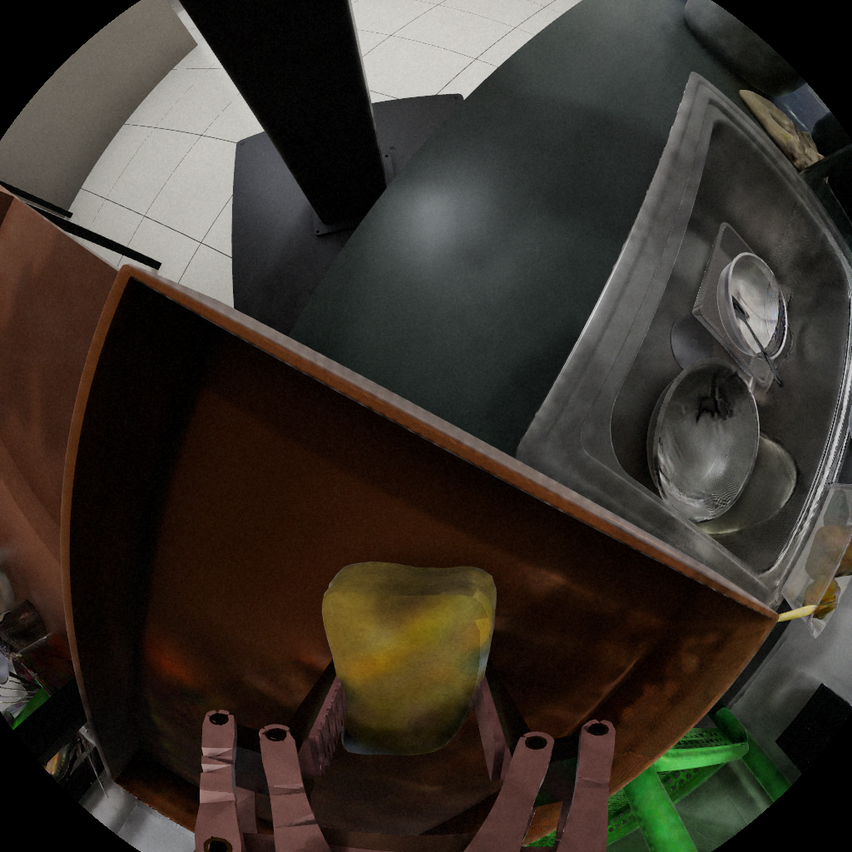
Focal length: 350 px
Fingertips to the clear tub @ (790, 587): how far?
0.398 m.
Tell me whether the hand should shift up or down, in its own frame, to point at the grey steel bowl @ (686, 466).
Up.
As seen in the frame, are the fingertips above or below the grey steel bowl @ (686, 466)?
Below.
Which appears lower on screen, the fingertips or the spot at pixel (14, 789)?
The spot at pixel (14, 789).
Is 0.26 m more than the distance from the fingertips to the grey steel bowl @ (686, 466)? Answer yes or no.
No.
